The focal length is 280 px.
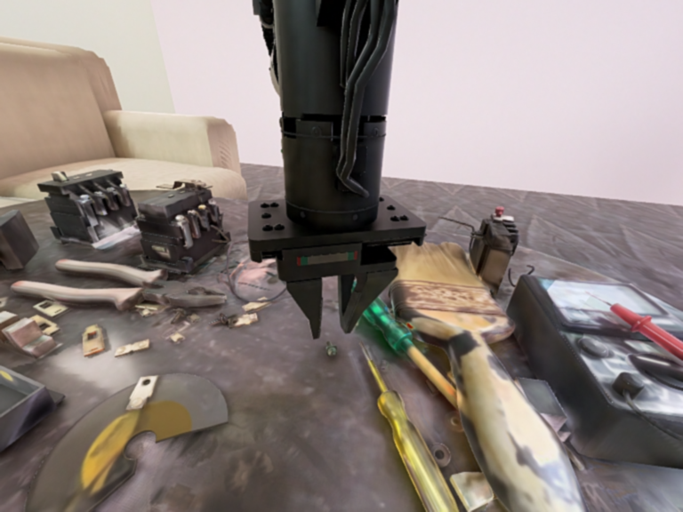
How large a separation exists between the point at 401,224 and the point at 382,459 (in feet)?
0.47

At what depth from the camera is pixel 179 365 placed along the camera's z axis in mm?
225

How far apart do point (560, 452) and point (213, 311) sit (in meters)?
0.28

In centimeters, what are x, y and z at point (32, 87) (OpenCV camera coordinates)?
(-103.7, -56.5, 94.7)

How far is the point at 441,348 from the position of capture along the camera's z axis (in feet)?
0.82

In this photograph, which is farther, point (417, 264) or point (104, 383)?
point (417, 264)

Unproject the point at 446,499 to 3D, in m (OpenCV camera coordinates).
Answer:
(0.054, 0.123, 0.143)

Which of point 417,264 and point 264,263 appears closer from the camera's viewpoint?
point 417,264

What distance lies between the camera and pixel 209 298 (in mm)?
280

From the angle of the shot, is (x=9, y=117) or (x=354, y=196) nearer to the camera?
(x=354, y=196)

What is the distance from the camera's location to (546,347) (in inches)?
8.60

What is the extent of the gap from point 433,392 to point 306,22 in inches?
9.17

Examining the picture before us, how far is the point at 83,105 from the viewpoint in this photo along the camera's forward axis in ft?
3.60

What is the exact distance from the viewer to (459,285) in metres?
0.30

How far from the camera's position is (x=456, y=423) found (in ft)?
0.63

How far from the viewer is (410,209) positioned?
209.8 centimetres

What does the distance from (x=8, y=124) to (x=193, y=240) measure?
1.13 m
